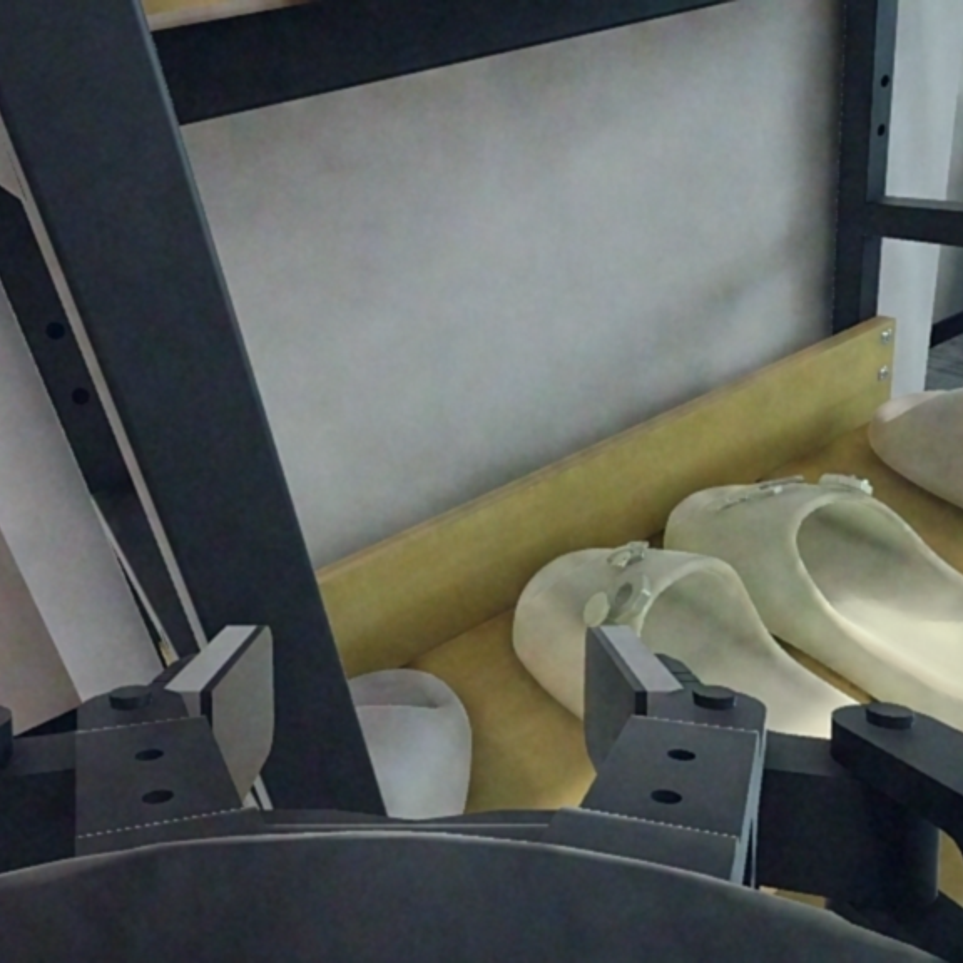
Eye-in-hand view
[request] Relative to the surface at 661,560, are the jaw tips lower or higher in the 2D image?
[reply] Lower.
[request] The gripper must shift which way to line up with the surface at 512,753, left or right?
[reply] right
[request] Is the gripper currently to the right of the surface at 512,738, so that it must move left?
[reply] No.
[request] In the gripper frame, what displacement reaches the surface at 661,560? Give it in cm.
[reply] right 12, down 4 and forward 31
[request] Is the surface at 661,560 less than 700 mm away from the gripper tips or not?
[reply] Yes.
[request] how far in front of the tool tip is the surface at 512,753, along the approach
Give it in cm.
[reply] 30
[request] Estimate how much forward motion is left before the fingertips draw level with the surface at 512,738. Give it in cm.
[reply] 31
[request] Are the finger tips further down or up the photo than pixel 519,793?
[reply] Up.
